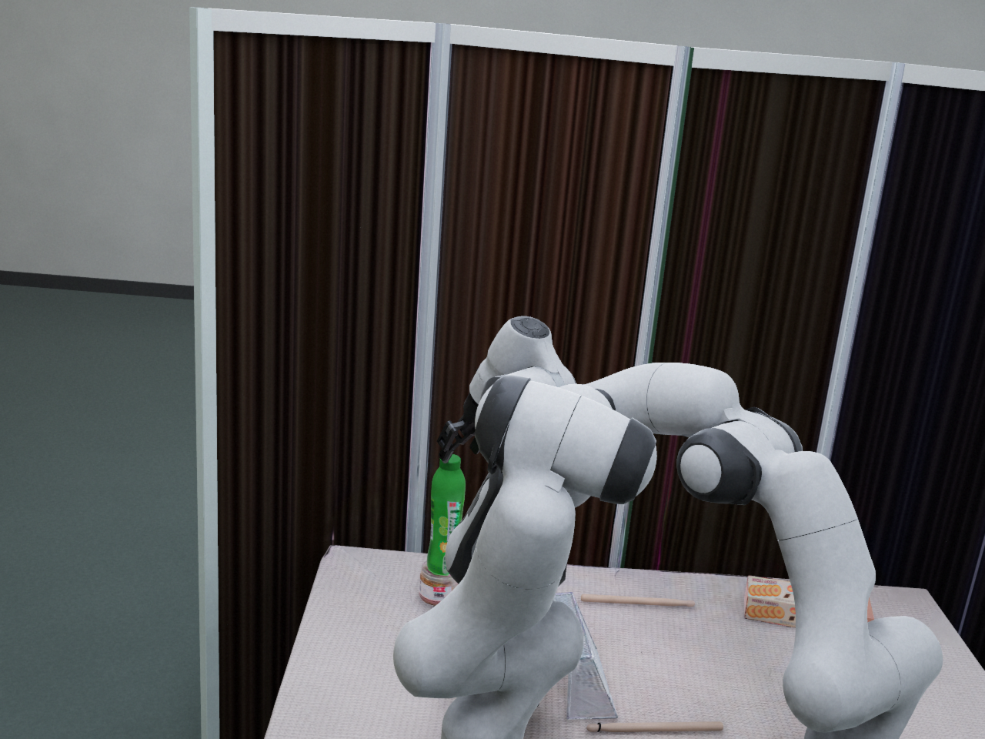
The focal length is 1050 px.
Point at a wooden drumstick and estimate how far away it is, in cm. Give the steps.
Location: (706, 727)
Edge pixels: (586, 727), (723, 726)
Span in pixels = √((723 − 586)² + (727 − 726)²) = 137 px
Real span ≈ 23.6 cm
Distance = focal length × real span ÷ span in pixels = 1050 × 23.6 ÷ 137 = 180.9 cm
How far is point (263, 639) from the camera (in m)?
2.266
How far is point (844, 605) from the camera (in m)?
1.352
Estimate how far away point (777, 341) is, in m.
2.196
